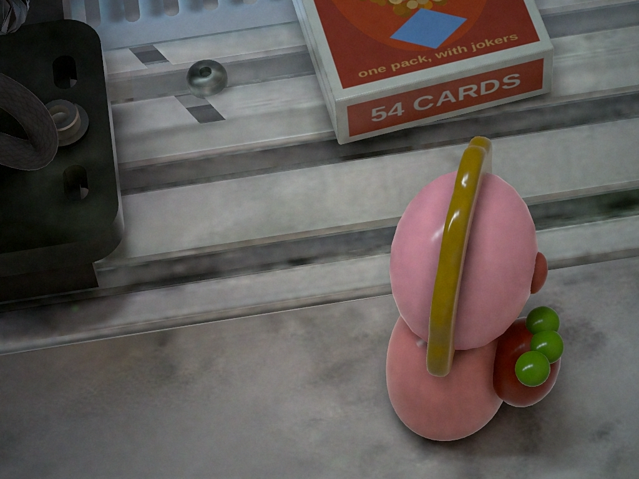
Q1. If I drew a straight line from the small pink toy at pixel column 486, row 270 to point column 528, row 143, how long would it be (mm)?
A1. 86

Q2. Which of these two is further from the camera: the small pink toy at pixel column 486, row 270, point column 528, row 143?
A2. point column 528, row 143

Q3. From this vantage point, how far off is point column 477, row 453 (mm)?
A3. 488

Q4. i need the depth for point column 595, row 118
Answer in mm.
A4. 549

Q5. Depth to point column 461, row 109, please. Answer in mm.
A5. 539

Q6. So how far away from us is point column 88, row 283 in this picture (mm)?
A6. 523

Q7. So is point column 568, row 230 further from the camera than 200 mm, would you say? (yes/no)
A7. Yes.

